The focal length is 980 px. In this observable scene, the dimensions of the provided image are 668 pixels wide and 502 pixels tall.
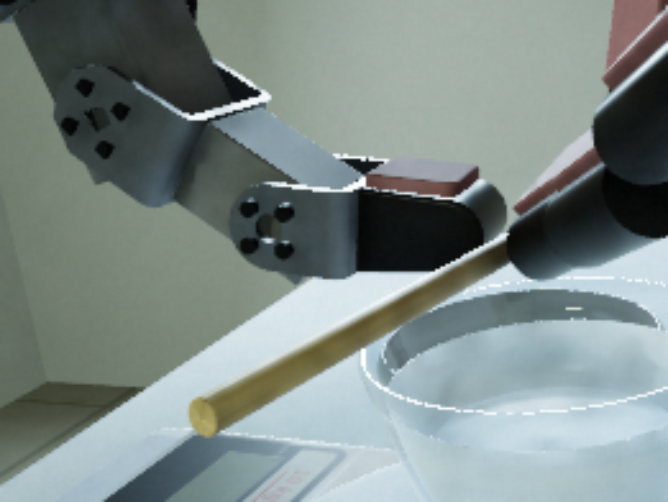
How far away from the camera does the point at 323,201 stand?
20.2 cm

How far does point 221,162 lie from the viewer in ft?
0.698

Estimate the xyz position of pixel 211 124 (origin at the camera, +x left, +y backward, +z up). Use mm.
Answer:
(27, -213, 28)

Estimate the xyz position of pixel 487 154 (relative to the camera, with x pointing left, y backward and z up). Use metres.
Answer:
(-0.315, -1.990, 0.197)

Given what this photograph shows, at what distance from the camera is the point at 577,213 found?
146mm

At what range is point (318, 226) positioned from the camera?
20.4cm

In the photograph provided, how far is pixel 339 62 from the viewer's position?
2085 mm

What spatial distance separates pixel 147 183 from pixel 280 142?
0.032 meters

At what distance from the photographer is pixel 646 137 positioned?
11.8cm

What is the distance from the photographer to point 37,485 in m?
0.366

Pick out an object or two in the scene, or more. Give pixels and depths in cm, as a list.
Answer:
- clear glass bowl (564, 475): 18.5 cm
- thin tan stick (244, 398): 13.6 cm

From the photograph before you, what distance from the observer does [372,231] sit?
20.6 centimetres
